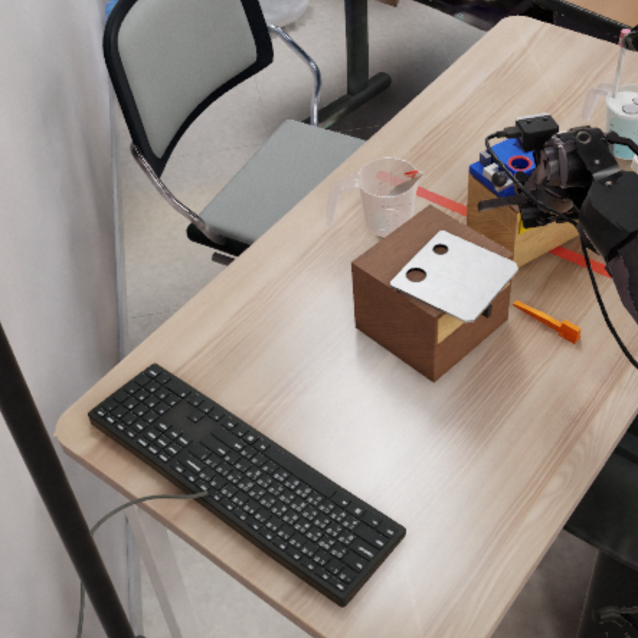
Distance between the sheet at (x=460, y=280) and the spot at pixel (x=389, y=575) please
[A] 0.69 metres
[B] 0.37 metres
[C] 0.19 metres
B
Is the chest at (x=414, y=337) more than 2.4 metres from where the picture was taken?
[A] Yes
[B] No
B
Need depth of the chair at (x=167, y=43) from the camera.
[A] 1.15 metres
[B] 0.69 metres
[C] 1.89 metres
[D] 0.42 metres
C
